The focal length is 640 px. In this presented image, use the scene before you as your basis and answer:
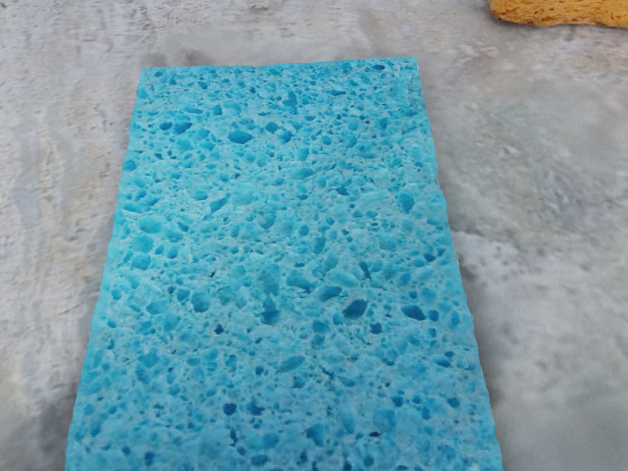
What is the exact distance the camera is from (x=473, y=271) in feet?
0.50

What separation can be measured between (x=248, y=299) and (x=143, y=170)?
4.5 cm

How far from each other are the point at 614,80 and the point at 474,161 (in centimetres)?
5.6

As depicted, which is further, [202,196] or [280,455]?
[202,196]

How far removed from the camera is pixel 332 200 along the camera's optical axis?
5.72 inches

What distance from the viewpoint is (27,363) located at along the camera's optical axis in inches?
5.53

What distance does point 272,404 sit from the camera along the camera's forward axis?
0.12 metres

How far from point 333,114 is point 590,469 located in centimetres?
9.8

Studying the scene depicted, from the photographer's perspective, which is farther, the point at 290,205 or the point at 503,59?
the point at 503,59

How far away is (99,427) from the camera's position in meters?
0.11

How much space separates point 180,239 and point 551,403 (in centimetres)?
8.6

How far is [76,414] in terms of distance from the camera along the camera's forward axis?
0.380 feet

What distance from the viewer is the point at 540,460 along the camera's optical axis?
12.5cm

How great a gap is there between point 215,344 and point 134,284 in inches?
0.90

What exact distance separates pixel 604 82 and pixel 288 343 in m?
0.13

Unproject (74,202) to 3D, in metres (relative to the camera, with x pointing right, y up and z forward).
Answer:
(-0.063, 0.009, 0.168)

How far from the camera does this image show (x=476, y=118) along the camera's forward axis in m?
0.18

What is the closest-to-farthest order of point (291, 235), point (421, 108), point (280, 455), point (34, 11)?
point (280, 455)
point (291, 235)
point (421, 108)
point (34, 11)

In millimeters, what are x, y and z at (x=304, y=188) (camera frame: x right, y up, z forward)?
(-2, 11, 148)

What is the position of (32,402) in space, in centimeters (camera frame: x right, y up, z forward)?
(-5.9, -3.5, 13.5)

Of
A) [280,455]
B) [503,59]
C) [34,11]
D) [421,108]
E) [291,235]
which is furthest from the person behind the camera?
[34,11]

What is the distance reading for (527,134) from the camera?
179mm

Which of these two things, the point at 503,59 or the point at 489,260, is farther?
the point at 503,59
